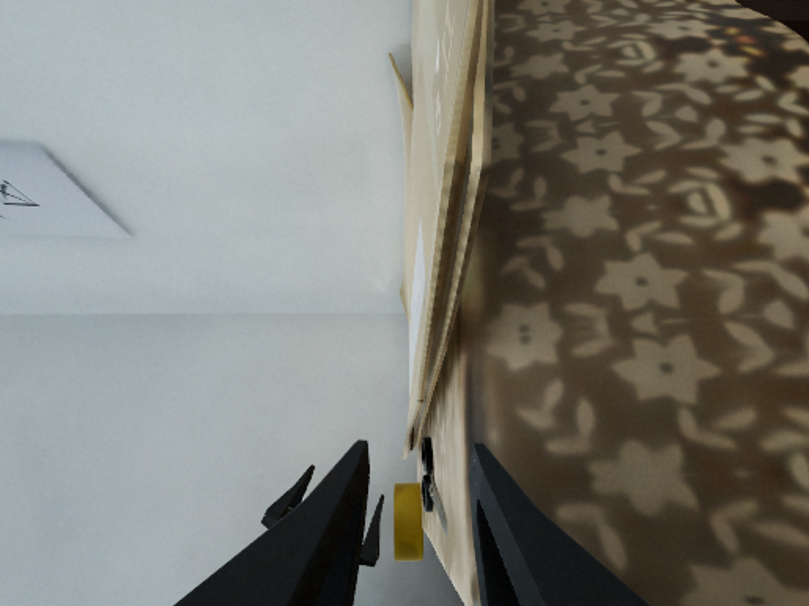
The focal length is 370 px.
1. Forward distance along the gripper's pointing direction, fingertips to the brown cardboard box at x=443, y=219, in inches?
roughly 0.7in
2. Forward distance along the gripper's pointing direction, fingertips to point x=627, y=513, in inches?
roughly 0.8in
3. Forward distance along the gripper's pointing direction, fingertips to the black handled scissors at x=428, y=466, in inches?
roughly 6.1in
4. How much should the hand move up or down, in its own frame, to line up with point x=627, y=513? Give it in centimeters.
down 4.7cm
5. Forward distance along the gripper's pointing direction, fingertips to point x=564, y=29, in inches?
roughly 11.3in
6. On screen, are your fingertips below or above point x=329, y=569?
above
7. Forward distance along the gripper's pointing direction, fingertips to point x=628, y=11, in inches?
roughly 12.1in
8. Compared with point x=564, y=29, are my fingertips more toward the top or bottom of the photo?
bottom
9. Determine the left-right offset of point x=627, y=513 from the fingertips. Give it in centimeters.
right 8.2cm
